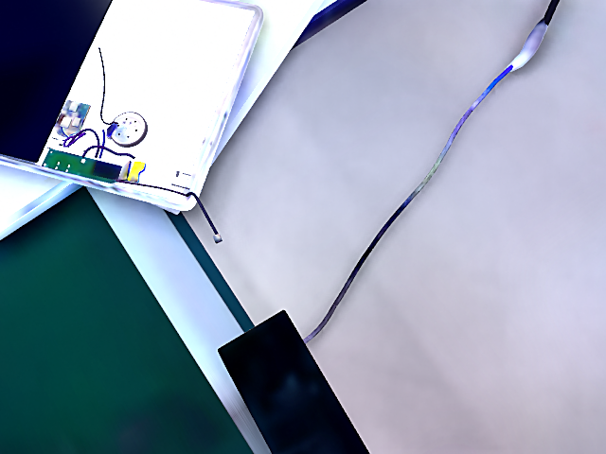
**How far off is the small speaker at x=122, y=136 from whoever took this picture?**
0.525 m or so.

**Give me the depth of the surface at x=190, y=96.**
Its depth is about 0.534 m.

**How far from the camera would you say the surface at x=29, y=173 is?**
The depth is 0.549 m.

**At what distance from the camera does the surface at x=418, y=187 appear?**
About 0.506 m from the camera.

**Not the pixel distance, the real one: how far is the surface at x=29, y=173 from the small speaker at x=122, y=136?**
I get 0.079 m.

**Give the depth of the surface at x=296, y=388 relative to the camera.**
0.370 m or so.

